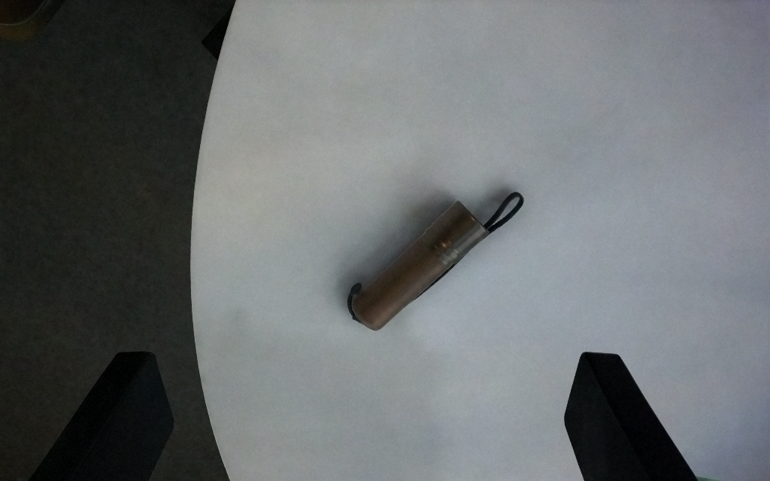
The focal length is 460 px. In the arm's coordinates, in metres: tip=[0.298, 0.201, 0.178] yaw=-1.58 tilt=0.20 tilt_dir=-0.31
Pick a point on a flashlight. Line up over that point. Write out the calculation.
Flashlight: pixel (380, 308)
Where the gripper would land: (362, 189)
Offset right in the image ≈ 0.010 m
Offset up in the image ≈ -0.066 m
Image right, in the arm's axes = (cos(yaw), sin(yaw)) = (cos(-1.58), sin(-1.58)) = (-0.009, -1.000)
Image up, in the arm's axes = (-sin(yaw), cos(yaw)) = (1.000, -0.009)
Move = offset right × image right + offset up × image up = 0.010 × (-0.009, -1.000) + (-0.066) × (1.000, -0.009) = (-0.066, -0.009) m
New position = tip + move = (0.298, 0.201) + (-0.066, -0.009) = (0.232, 0.192) m
Length of the move = √((-0.066)² + (-0.009)²) = 0.067 m
Lined up before moving (within 0.02 m)? 0.067 ≥ 0.02, so no
